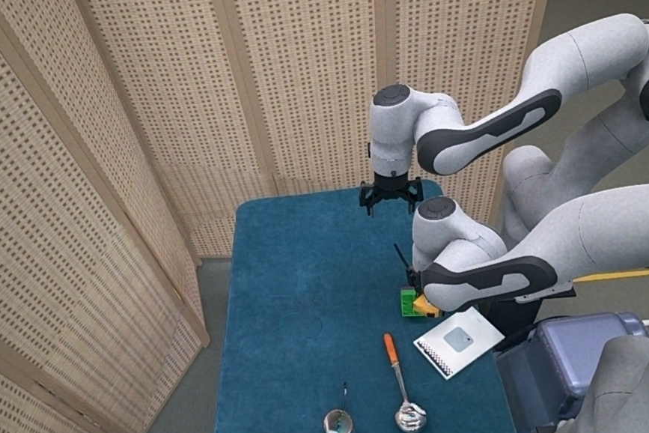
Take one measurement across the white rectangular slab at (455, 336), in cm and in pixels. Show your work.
Physical size ≈ 12.6 cm
Edges: (444, 320), (473, 360)
Size in pixels = √((473 − 444)² + (360 − 320)²) = 49 px
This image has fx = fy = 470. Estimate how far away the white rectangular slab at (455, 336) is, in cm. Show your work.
Depth = focal length × physical size ÷ size in pixels = 470 × 12.6 ÷ 49 = 120.9 cm
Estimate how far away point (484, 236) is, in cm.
84.9
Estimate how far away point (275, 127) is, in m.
1.820
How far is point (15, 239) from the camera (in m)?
1.220
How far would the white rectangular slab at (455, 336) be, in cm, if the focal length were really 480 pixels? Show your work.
Depth = focal length × physical size ÷ size in pixels = 480 × 12.6 ÷ 49 = 123.4 cm
